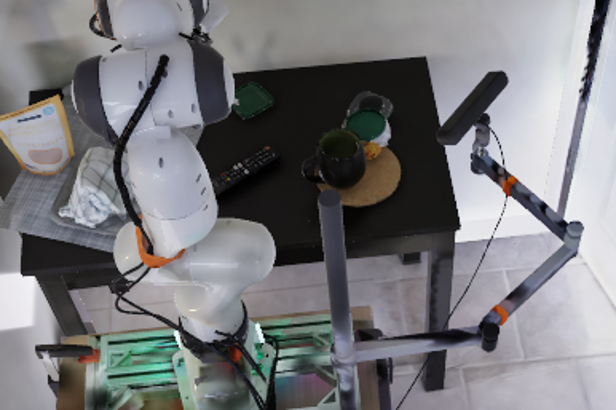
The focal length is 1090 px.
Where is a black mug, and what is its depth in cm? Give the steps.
Position in the image: (337, 166)
Edges: (323, 183), (356, 134)
Size in pixels = sqrt((356 - 323)^2 + (183 - 134)^2) = 59 px
True size: about 12.4 cm
Depth = focal length * true size / size in pixels = 1090 * 12.4 / 59 = 229.1 cm
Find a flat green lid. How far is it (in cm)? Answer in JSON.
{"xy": [251, 104], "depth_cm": 245.1}
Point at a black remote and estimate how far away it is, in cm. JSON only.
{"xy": [260, 163], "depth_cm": 234.0}
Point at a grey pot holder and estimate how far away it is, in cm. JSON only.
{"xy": [61, 200], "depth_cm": 228.5}
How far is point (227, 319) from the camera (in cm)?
188.1
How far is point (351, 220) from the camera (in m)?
2.299
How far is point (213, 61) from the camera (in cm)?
149.5
